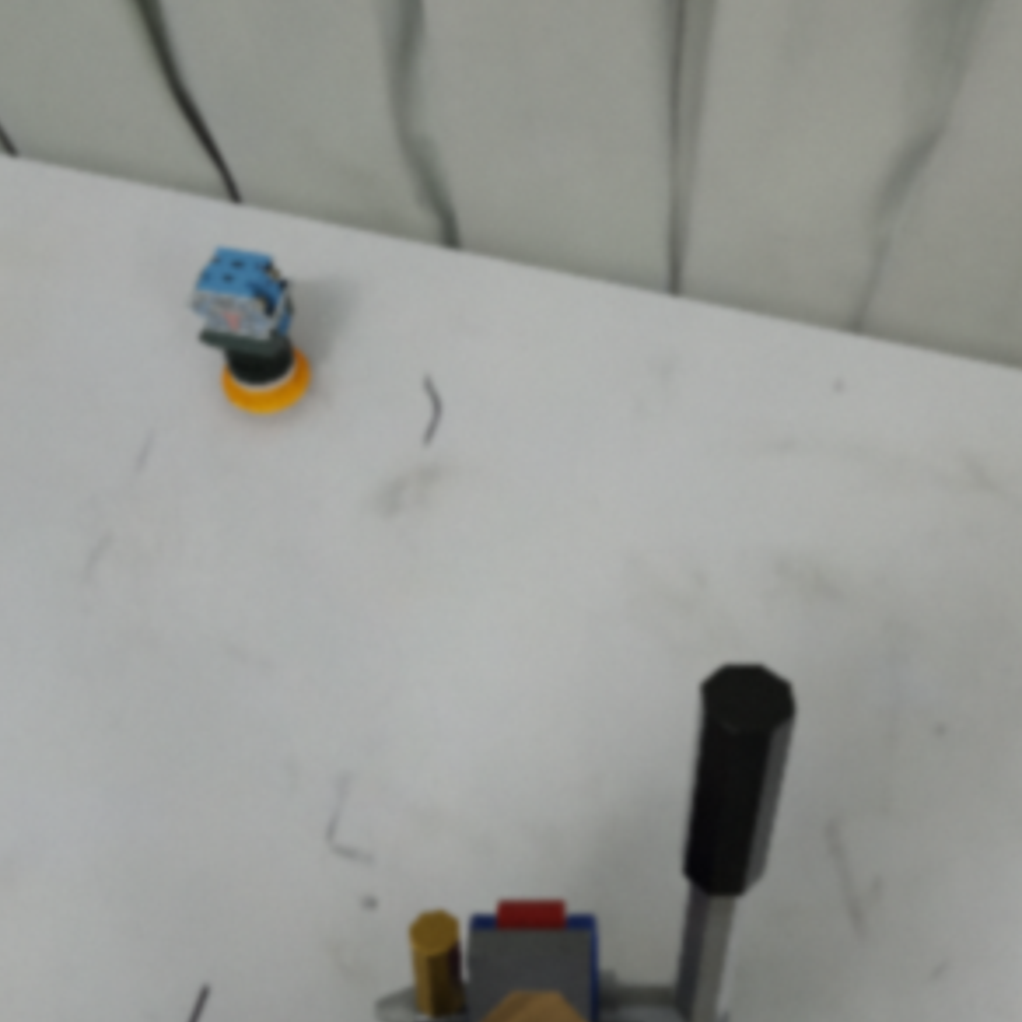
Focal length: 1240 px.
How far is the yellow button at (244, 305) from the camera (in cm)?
56.5
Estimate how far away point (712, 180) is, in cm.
57.9
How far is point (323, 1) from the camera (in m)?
0.55
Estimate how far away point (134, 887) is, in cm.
47.0
